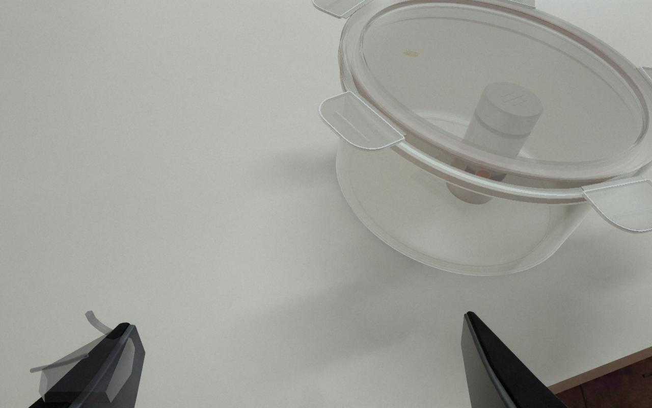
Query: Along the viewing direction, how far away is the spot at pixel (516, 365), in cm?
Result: Around 8.8 cm.
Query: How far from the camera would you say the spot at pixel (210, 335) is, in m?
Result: It's about 0.217 m away.
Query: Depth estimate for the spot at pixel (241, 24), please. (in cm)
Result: Roughly 40.3 cm.
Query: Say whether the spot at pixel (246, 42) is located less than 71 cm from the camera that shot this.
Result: yes
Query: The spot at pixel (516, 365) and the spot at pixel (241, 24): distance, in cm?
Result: The distance is about 37.6 cm.
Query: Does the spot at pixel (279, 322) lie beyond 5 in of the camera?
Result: yes
